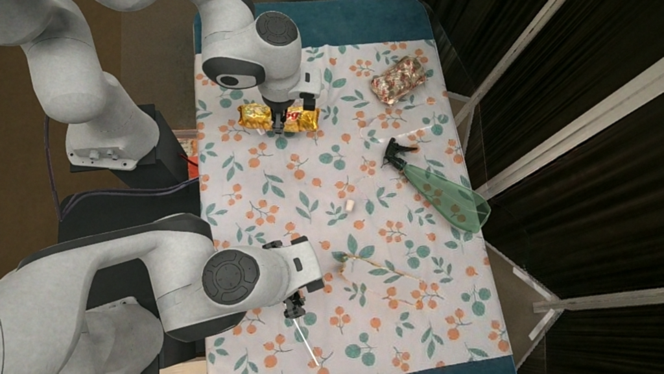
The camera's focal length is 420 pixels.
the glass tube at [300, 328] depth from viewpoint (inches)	37.5
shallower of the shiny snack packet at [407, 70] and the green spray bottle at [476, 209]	green spray bottle
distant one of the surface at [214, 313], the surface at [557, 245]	surface at [557, 245]
